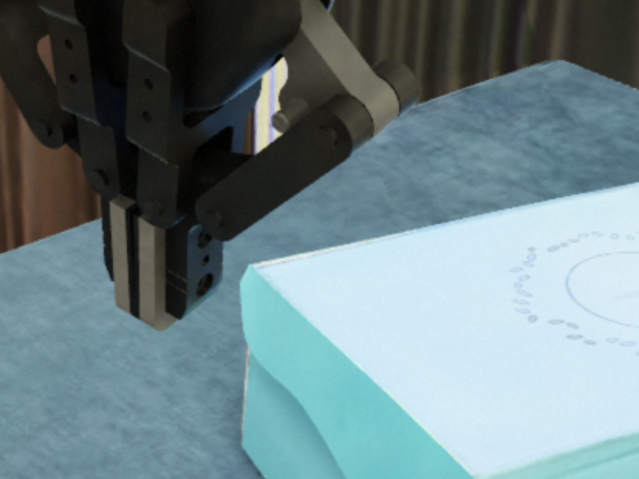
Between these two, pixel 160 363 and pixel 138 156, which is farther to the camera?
pixel 160 363

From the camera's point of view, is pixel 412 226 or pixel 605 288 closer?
pixel 605 288

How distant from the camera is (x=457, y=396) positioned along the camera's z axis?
0.619 metres

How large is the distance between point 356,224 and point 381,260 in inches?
9.74

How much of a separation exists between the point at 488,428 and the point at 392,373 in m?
0.056

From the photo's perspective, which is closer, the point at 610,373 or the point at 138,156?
the point at 138,156

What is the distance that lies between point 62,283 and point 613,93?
18.13 inches

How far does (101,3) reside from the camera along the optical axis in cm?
34.7

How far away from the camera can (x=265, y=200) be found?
1.134 ft

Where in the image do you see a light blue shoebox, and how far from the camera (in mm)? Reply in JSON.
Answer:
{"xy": [455, 383], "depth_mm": 628}

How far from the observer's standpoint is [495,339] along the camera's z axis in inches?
26.13

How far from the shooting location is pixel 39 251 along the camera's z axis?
94.1 cm

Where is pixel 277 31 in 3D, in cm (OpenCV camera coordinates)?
(-0.8, -4.2, 32.0)

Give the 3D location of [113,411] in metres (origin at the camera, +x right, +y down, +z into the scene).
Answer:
(-0.104, 0.087, 0.802)

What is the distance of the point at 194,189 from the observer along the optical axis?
0.367 meters

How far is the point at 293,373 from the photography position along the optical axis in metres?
0.698

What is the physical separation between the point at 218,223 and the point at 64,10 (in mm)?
58

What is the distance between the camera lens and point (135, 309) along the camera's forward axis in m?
0.401
